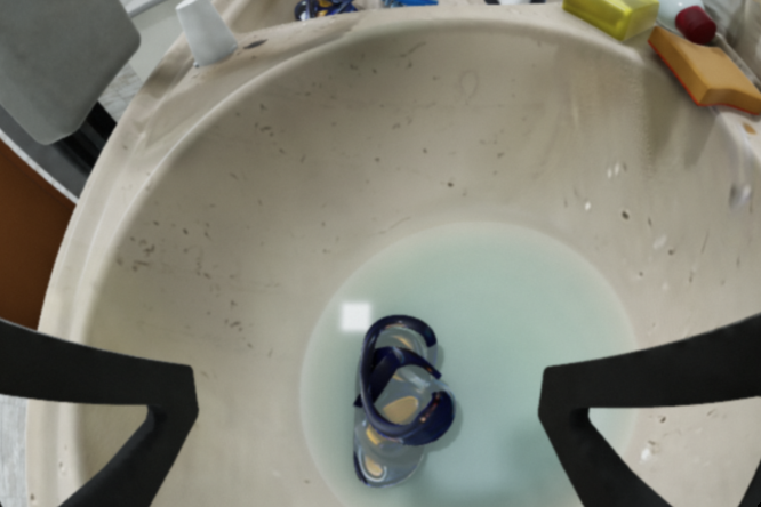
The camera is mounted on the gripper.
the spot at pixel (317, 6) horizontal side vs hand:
Left.
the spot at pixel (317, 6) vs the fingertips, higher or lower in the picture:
Higher.
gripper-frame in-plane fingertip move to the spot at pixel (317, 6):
Left 6.2 cm, then up 31.4 cm.
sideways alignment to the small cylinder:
Left 11.5 cm.
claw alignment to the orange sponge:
Right 20.7 cm, then up 13.5 cm.
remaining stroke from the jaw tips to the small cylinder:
9.3 cm.
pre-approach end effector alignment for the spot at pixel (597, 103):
Right 17.2 cm, then up 14.6 cm.
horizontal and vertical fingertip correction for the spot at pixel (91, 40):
Left 28.5 cm, then up 24.4 cm.
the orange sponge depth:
11.3 cm.
